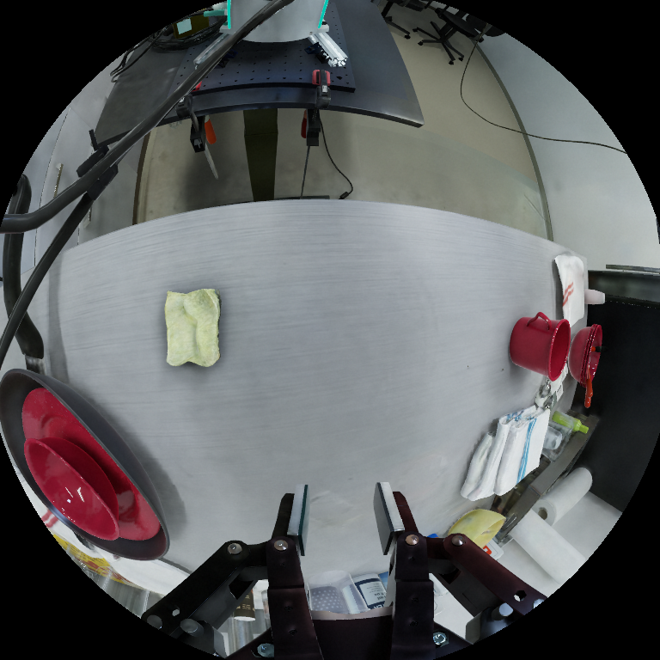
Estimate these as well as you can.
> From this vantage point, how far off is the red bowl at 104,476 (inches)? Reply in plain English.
The red bowl at 104,476 sits 5.9 inches from the camera.
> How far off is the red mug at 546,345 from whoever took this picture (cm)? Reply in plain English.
Looking through the camera, the red mug at 546,345 is about 22.3 centimetres away.
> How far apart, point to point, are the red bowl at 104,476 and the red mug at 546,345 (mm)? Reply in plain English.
The red bowl at 104,476 and the red mug at 546,345 sit about 580 millimetres from each other.
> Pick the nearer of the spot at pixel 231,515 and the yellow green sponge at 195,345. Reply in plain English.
Between the spot at pixel 231,515 and the yellow green sponge at 195,345, the one more in the foreground is the yellow green sponge at 195,345.
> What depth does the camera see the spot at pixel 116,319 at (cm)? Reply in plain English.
Measured from the camera, the spot at pixel 116,319 is 16.7 centimetres away.
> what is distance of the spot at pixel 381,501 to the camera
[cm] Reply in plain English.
The spot at pixel 381,501 lies at roughly 9.3 centimetres from the camera.
